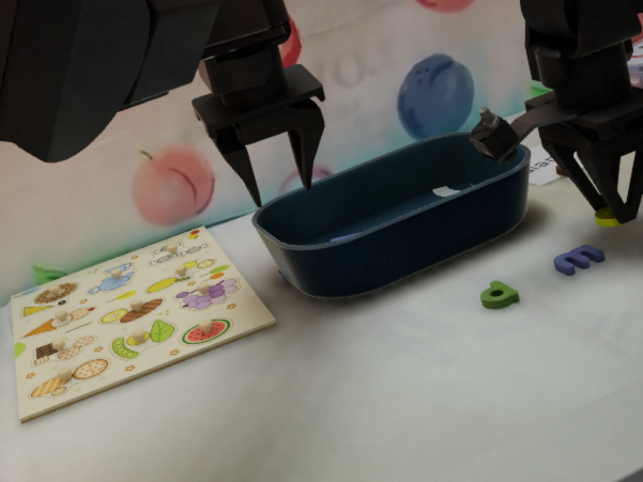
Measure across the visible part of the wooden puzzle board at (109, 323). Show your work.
True size ≈ 22.0 cm
Edge pixels: (15, 360), (239, 273)
Apparent size = √((239 - 15)² + (360 - 273)²) = 240 px
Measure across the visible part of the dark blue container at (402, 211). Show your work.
True size ≈ 23.3 cm
Edge pixels: (276, 263), (530, 162)
Apparent size = √((530 - 276)² + (263 - 162)²) = 273 px
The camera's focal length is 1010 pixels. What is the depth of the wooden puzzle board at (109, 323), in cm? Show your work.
Depth = focal length · true size / apparent size = 1010 · 22.0 / 240 = 92.6 cm
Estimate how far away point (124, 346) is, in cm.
87.4
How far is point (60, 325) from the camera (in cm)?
96.3
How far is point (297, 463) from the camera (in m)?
0.645
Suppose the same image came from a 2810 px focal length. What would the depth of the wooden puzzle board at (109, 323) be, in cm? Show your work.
Depth = focal length · true size / apparent size = 2810 · 22.0 / 240 = 257.6 cm
